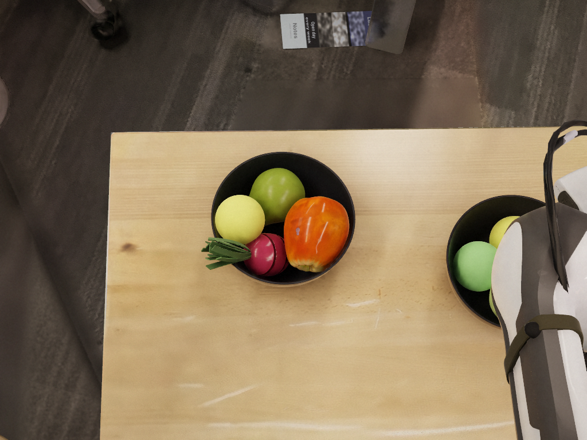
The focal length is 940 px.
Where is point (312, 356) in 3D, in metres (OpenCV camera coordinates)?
(0.023, 0.162, 1.119)

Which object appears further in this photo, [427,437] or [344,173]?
[344,173]

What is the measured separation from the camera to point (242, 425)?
108.4 cm

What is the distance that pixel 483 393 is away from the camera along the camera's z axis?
111.3cm

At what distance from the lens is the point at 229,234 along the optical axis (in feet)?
3.588

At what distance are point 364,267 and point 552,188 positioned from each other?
53.0cm

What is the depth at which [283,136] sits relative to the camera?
122.6 centimetres

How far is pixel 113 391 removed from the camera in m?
1.091

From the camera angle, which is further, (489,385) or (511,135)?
(511,135)

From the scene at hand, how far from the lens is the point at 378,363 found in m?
1.120

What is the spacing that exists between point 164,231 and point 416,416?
1.239 feet

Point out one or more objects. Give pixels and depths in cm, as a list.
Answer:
- magenta vegetable (254, 253): 109.9 cm
- yellow ball (240, 226): 108.6 cm
- orange-red toy fruit (318, 247): 108.2 cm

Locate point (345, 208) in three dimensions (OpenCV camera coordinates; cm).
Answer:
(6.4, -1.4, 114.1)

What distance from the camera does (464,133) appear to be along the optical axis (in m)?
1.242

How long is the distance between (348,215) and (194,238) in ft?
0.636

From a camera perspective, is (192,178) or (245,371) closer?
(245,371)

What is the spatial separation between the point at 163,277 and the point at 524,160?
1.610 ft

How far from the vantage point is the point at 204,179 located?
119.7cm
